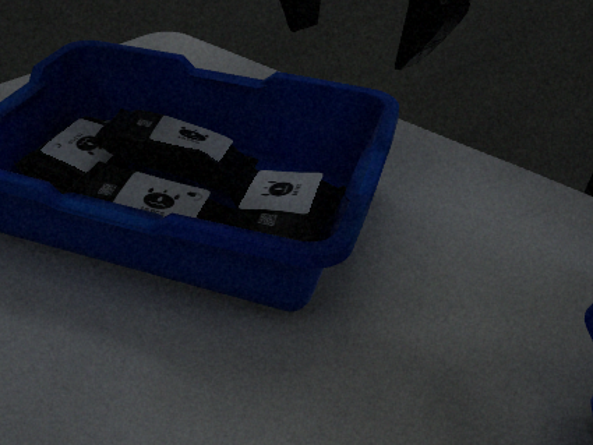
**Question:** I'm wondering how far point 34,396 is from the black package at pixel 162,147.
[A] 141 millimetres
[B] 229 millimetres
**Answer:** [B]

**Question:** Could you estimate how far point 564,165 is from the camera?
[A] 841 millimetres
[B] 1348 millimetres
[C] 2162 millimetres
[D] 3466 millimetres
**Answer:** [C]

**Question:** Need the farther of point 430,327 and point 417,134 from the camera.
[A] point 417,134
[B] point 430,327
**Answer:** [A]

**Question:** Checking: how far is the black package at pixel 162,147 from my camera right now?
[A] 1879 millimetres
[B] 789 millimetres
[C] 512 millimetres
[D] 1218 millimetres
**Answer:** [C]

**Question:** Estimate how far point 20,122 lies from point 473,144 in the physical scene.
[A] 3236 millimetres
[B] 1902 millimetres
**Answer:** [B]

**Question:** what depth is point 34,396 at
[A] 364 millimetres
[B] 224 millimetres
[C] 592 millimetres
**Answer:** [A]

